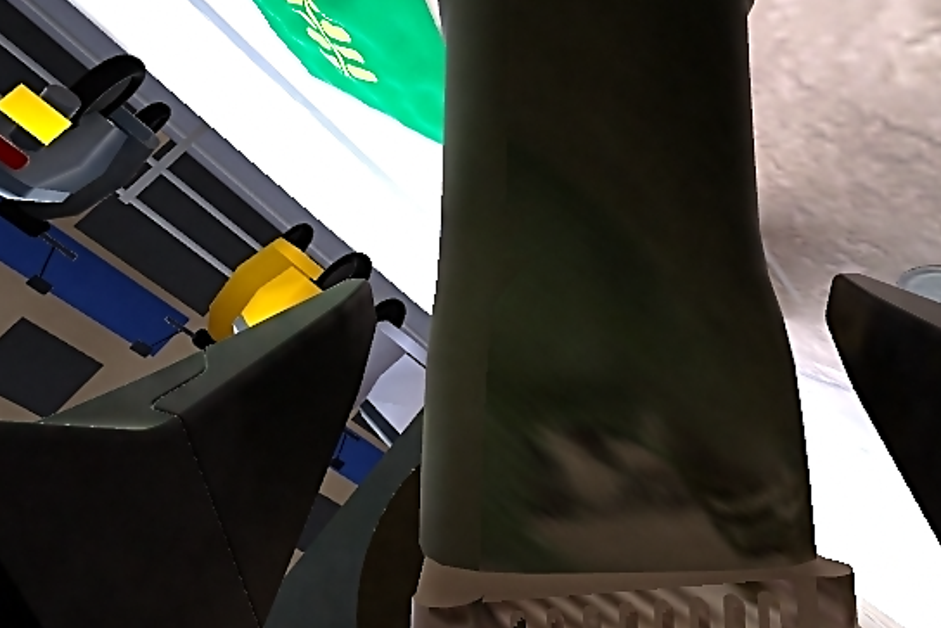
[request] From where this photo was taken, how far away is pixel (x=452, y=30)? Round it.
[reply] 11 cm
[request] To center pixel (x=452, y=30) on the gripper's axis, what sideways and vertical motion is required? Round it.
[reply] left 3 cm and up 5 cm
